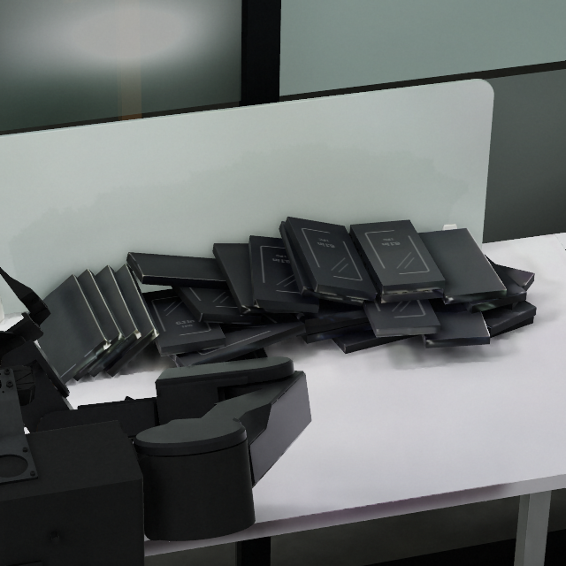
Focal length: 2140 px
Operator: What's the length of the vector from the spot at pixel [84, 358] to the heaped black box at [306, 285]? No need to be exact.
Robot: 33 centimeters.
Operator: I'd like the distance from the camera to the spot at pixel [111, 130]. No need to be exact.
Robot: 302 centimeters.
Operator: If I'm looking through this camera, how far away is the spot at pixel [464, 423]? No need to be exact.
Robot: 293 centimeters.
Operator: Find the depth of the spot at pixel [56, 130]. No need to be exact.
Robot: 300 centimeters.
Operator: How much distance separates the camera from the heaped black box at [306, 285]? No need to be exact.
Robot: 303 centimeters.
Operator: What's the depth of the spot at pixel [84, 358] in this frame? No need to be exact.
Robot: 298 centimeters.
Operator: What's the depth to the spot at pixel [101, 304]? No need to be exact.
Robot: 305 centimeters.
